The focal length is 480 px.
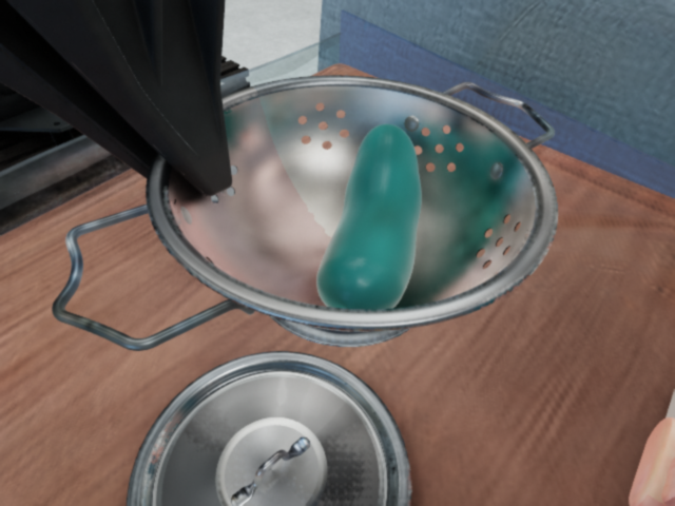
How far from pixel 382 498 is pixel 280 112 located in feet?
0.451

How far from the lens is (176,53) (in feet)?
0.374

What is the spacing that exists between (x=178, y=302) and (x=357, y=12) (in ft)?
1.207

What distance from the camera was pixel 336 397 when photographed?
19.5 centimetres

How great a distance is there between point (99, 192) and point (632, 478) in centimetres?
29.4

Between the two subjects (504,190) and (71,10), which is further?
(504,190)

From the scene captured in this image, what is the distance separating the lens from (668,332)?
22.4 centimetres

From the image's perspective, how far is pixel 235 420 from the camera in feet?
0.606

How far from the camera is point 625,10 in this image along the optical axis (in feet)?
1.111

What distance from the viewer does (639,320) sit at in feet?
0.749

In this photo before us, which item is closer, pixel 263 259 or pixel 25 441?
pixel 263 259

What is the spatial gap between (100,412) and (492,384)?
6.30 inches

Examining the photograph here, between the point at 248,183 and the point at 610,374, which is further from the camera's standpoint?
the point at 610,374

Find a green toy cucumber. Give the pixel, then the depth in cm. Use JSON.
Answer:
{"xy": [383, 273], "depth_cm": 10.3}

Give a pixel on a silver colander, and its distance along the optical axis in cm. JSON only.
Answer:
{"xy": [288, 201], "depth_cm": 15.2}

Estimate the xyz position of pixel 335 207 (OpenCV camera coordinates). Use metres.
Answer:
(-0.001, -0.015, 0.154)

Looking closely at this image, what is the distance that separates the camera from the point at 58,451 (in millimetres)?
178

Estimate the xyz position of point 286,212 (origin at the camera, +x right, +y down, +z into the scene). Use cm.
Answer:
(-1.6, -1.3, 14.9)

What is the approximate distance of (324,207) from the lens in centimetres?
15.4
